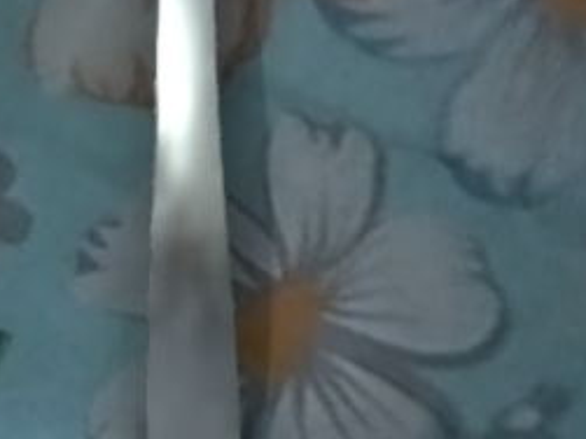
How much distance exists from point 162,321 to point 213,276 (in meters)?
0.010

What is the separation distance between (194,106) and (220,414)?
47 mm

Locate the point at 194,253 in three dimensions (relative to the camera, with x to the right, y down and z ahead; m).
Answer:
(-0.014, 0.005, 0.104)

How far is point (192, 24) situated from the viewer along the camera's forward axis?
0.321 ft

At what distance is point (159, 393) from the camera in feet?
0.368

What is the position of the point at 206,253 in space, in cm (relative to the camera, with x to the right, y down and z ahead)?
(-1.2, 0.5, 10.4)

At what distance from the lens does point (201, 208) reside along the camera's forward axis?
0.102 meters

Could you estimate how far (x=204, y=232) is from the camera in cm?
10.3

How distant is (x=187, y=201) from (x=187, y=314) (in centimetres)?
1.7

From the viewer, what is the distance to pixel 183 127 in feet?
0.325

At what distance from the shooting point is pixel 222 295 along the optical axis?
0.350 feet

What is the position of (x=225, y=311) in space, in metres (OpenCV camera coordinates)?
(-0.010, 0.013, 0.108)

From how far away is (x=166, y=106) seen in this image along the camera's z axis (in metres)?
0.099

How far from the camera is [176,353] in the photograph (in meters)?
0.109

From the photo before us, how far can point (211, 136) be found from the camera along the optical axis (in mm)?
100
